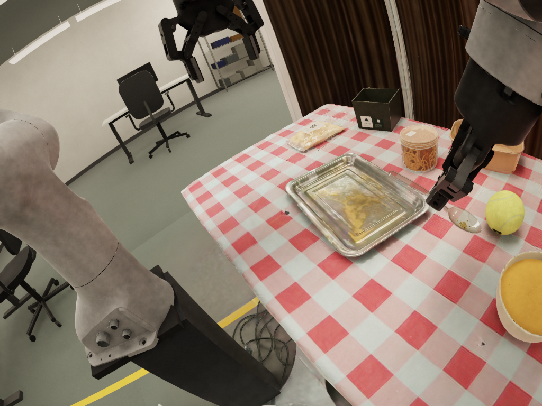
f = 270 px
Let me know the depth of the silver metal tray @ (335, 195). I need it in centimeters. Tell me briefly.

Roughly 52.5 cm from the viewpoint.

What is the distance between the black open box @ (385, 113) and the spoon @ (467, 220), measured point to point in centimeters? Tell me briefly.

Approximately 44.1 cm.

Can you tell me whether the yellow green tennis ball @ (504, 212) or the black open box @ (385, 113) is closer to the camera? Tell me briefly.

It looks like the yellow green tennis ball is nearer.

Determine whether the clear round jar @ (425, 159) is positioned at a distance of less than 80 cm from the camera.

yes

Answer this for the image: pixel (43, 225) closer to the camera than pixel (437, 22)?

yes

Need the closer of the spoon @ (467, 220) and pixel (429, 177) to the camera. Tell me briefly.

Looks like the spoon @ (467, 220).

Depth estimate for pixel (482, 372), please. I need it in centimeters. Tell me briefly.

It's roughly 19.8 cm from the lens.

